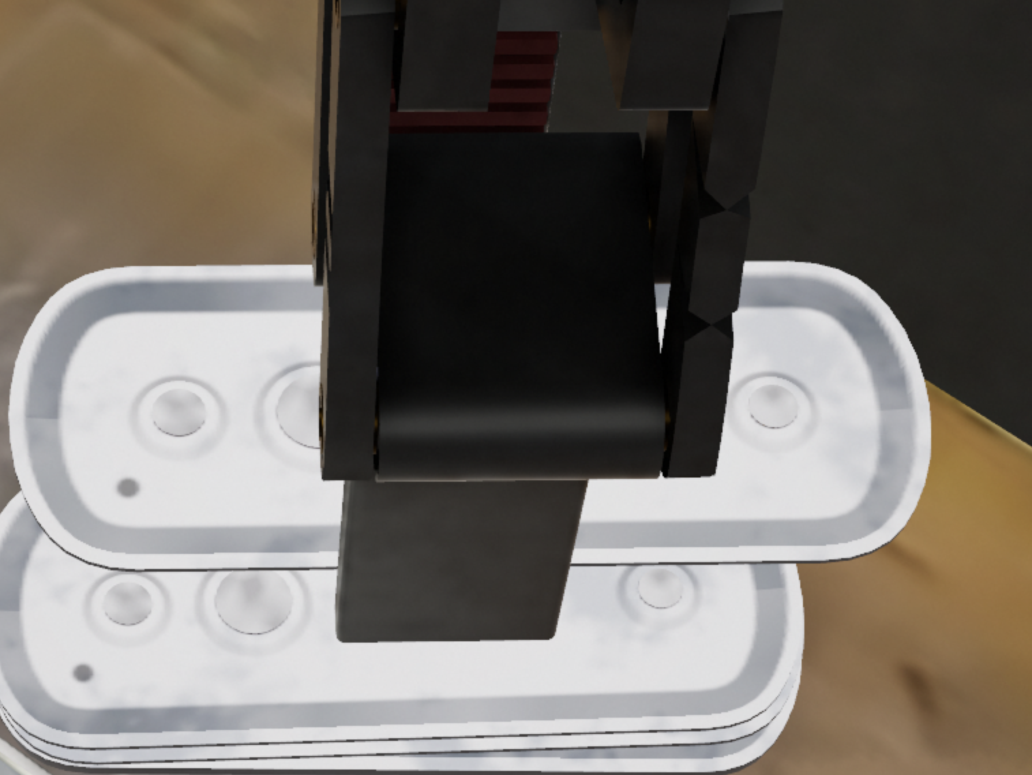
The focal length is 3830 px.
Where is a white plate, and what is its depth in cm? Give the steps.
Position in the image: (220, 493)
Edges: (9, 421), (278, 417)
Apparent size = √((278 - 9)² + (421 - 417)²) = 269 px
Physical size ≈ 2.9 cm
Depth = focal length × physical size / apparent size = 3830 × 2.9 / 269 = 41.3 cm
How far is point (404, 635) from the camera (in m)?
0.398
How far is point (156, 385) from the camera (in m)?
0.411
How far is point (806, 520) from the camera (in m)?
0.407
